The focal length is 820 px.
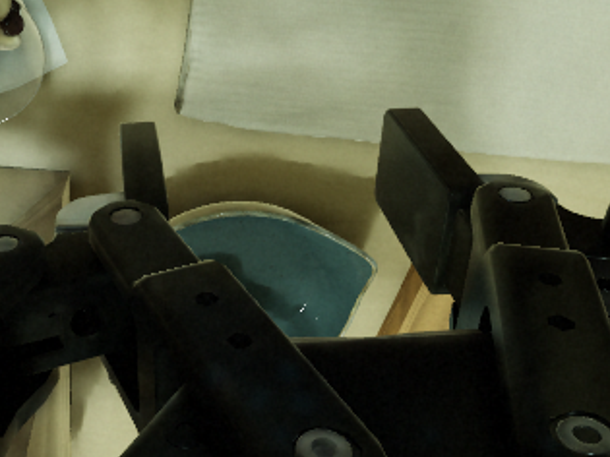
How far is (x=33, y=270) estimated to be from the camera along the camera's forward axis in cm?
11.2

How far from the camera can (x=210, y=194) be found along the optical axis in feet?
1.93

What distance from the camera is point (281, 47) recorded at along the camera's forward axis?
0.52 metres

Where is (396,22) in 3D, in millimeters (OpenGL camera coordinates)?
(54, 128, -531)

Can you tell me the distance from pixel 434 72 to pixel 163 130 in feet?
0.59

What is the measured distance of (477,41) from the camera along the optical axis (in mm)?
552

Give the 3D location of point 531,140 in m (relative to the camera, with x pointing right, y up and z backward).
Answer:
(0.151, 0.061, -0.607)

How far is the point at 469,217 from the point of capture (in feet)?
0.46

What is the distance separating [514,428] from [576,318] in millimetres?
19

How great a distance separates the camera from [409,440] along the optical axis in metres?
0.09

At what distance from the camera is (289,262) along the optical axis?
24.90 inches

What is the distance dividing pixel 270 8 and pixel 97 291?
410mm

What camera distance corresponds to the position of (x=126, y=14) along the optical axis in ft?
1.62

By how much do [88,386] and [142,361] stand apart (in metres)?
0.60

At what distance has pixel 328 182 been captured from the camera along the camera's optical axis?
1.981 ft

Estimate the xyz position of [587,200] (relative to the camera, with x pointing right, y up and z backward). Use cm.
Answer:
(20.5, 2.1, -66.4)
